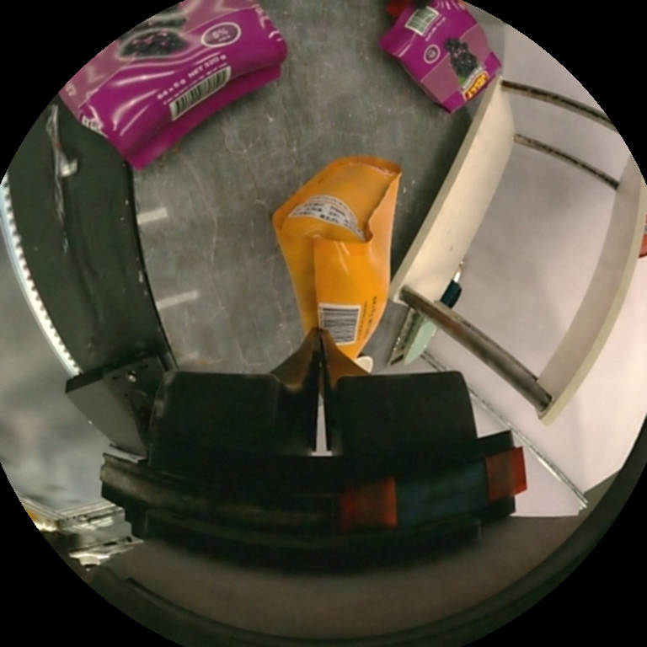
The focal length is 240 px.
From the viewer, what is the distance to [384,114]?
219 millimetres

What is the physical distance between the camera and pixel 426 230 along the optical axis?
1.016 feet

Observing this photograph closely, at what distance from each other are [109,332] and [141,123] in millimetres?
197

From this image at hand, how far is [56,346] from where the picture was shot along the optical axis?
13.9cm

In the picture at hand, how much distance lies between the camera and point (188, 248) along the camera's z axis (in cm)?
19.7

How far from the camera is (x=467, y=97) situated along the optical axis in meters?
0.18

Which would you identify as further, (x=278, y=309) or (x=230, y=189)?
(x=278, y=309)

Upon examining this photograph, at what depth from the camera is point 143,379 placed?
0.676 ft

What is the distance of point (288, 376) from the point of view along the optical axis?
7.6 centimetres

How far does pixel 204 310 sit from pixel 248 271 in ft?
0.22

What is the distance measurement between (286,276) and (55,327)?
0.28 m

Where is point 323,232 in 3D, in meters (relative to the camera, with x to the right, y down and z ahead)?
(0.000, -0.045, 0.114)

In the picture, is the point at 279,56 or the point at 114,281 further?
the point at 114,281

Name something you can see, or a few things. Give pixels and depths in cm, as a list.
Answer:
- purple candy bag (440, 85): 17.1 cm
- orange candy bag (357, 195): 13.2 cm

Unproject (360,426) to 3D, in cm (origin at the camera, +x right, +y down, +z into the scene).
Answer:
(0.5, 1.4, 3.0)

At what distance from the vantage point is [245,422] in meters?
0.03

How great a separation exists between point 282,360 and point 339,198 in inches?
11.75

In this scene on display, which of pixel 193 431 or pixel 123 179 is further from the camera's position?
pixel 123 179
